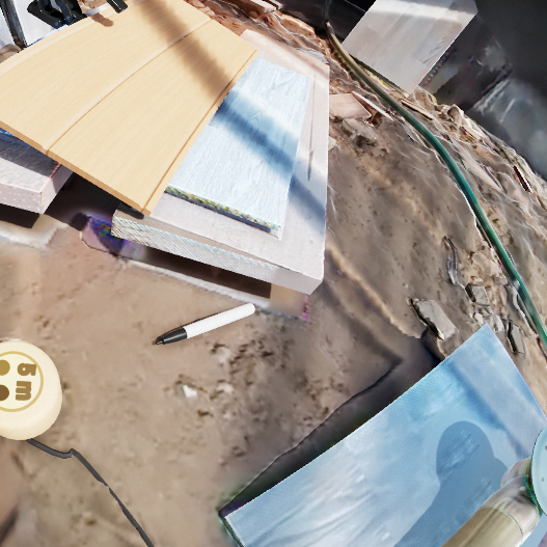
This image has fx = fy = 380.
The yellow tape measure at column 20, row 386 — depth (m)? approximately 0.22 m
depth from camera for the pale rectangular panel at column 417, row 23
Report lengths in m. approximately 0.98 m
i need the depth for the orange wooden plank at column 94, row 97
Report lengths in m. approximately 0.31 m
